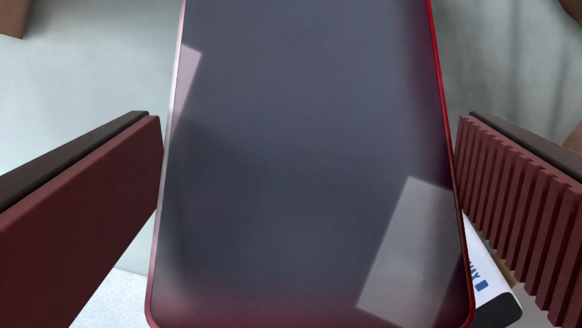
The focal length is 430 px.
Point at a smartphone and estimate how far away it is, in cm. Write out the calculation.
Position in the image: (261, 133)
Edge pixels: (164, 150), (452, 150)
Size in pixels = 452 - 164 = 288 px
Physical size ~ 7.7 cm
Depth = focal length * physical size / size in pixels = 430 * 7.7 / 288 = 11.5 cm
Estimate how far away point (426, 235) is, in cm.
10.7
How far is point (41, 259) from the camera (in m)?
0.061
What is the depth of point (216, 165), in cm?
11.4
